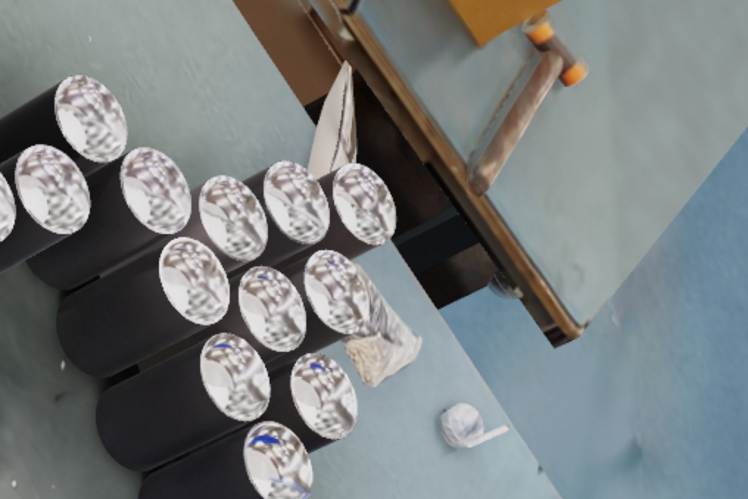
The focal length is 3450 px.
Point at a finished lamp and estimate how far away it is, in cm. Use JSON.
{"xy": [218, 386], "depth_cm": 332.1}
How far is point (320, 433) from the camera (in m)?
3.347
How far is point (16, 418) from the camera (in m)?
3.291
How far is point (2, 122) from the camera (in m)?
3.304
